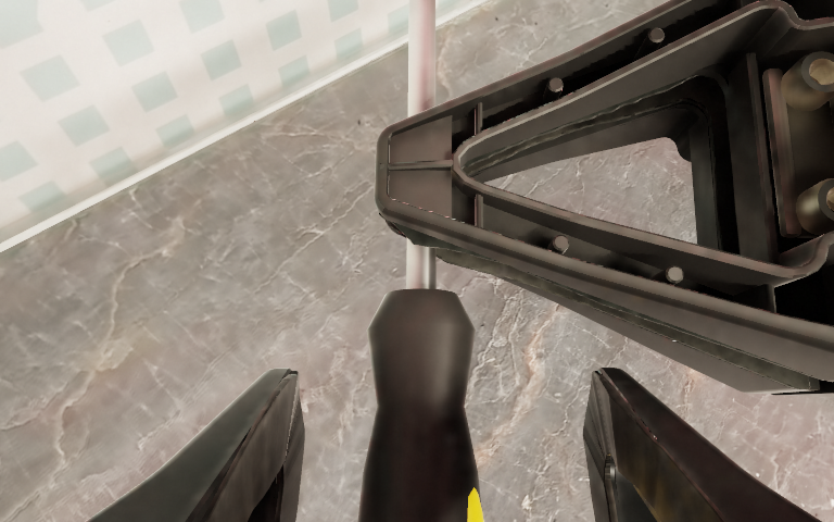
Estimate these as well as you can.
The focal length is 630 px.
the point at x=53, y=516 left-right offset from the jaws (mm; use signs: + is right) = -234
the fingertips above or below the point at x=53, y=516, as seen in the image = above
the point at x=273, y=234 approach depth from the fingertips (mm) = 356
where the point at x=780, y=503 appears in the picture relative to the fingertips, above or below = below
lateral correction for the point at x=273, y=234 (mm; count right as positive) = -117
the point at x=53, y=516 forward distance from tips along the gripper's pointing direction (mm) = 179
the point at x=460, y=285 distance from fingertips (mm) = 372
